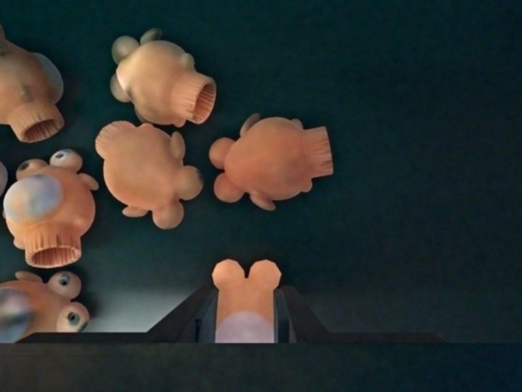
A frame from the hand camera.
Does a 7cm opening suffice to grasp the loose figurine @ x=138, y=80 across its width? Return a boolean.
Answer:
true
Can you estimate how long the loose figurine @ x=138, y=80 is?
Answer:
4.6cm
Checking: how far is the loose figurine @ x=138, y=80 from my camera right now?
Answer:
13.0cm
